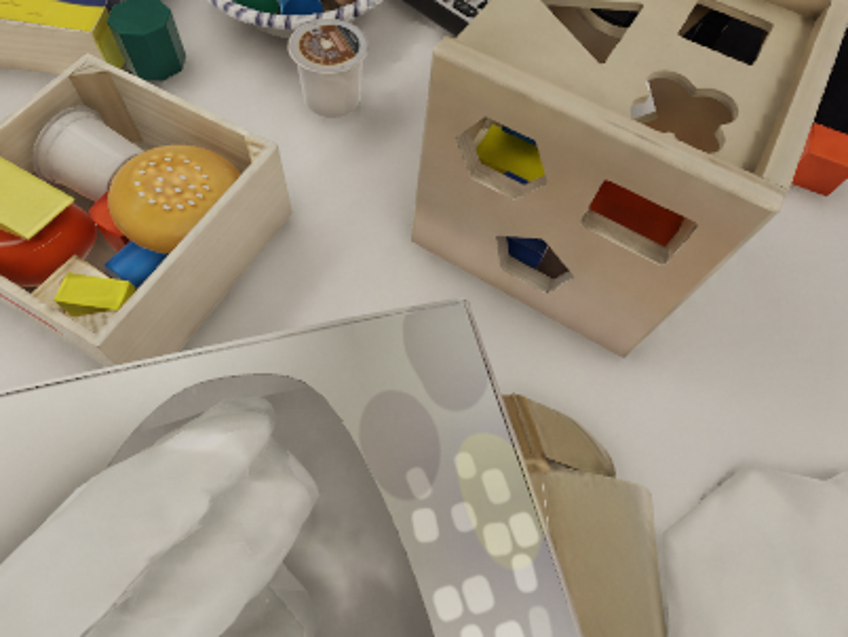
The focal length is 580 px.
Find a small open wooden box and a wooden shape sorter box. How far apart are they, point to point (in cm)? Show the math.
Small open wooden box: pixel (207, 256), depth ≈ 29.2 cm
Wooden shape sorter box: pixel (625, 287), depth ≈ 27.4 cm
Difference in the image plane ≈ 20.3 cm
Depth difference = 29.2 - 27.4 = 1.8 cm
Distance = sqrt(difference in the image plane^2 + depth difference^2) = sqrt(20.3^2 + 1.8^2) = 20.4 cm
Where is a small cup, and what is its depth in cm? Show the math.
Position in the image: (323, 72)
Edge pixels: (329, 18), (329, 118)
Span in the image = 118 - 18 = 100 px
Real span ≈ 6.2 cm
Depth = focal length * real span / span in the image = 580 * 6.2 / 100 = 36.0 cm
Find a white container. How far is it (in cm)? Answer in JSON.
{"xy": [55, 159], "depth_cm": 32.0}
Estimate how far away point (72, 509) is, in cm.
8.3
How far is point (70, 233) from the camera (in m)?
0.294
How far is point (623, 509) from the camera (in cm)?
23.4
